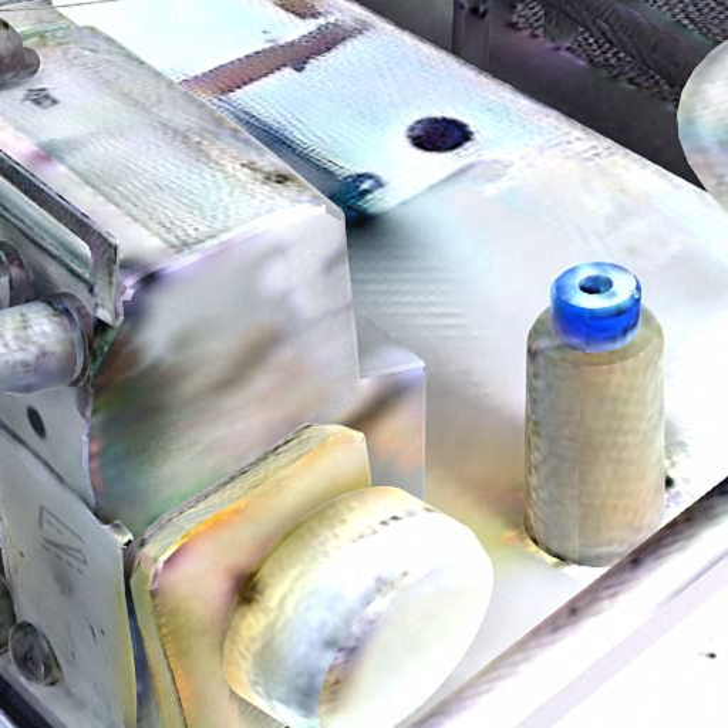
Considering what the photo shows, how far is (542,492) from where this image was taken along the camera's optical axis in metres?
0.691

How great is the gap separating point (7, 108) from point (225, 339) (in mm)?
111

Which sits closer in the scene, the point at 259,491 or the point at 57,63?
the point at 259,491

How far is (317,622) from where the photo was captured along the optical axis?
1.837ft

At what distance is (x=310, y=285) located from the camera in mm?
560

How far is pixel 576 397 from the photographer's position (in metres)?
0.655

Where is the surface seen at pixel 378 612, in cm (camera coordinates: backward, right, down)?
(-56.3, 0.5, 7.9)

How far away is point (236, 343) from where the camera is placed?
55.2cm

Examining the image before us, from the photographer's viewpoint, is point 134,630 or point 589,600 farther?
point 134,630

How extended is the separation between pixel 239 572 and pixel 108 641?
5.5 cm

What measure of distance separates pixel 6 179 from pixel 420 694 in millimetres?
227

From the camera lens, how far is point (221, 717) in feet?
1.954

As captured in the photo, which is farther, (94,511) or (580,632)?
(94,511)

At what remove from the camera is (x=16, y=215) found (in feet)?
1.779

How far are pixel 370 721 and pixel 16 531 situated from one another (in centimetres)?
14.0

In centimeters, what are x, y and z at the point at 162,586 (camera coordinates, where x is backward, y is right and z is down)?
(-55.2, -6.3, 6.9)

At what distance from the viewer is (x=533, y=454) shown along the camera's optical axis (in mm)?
685
